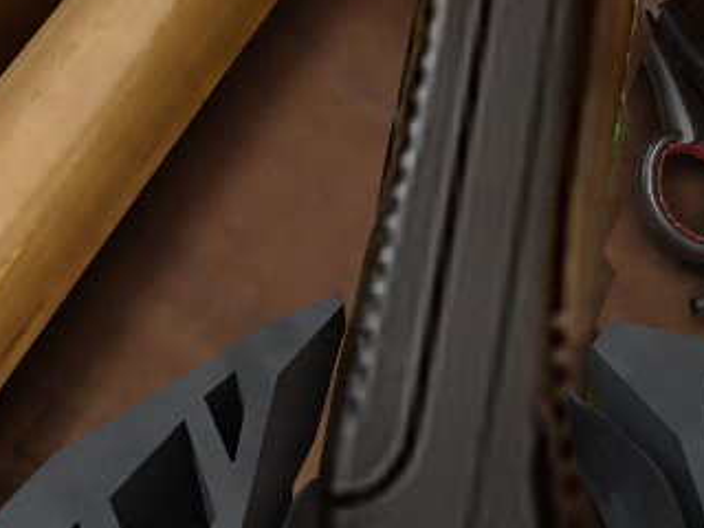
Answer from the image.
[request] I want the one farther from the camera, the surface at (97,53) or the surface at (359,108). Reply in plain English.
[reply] Between the surface at (97,53) and the surface at (359,108), the one lying at greater depth is the surface at (359,108).
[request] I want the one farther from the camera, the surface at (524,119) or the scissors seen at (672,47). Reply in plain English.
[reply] Between the surface at (524,119) and the scissors seen at (672,47), the one lying at greater depth is the scissors seen at (672,47).
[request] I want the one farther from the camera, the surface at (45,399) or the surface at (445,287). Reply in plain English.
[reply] Between the surface at (45,399) and the surface at (445,287), the one lying at greater depth is the surface at (45,399).
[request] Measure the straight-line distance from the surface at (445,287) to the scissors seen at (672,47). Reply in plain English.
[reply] As the crow flies, the surface at (445,287) to the scissors seen at (672,47) is 19.4 cm.
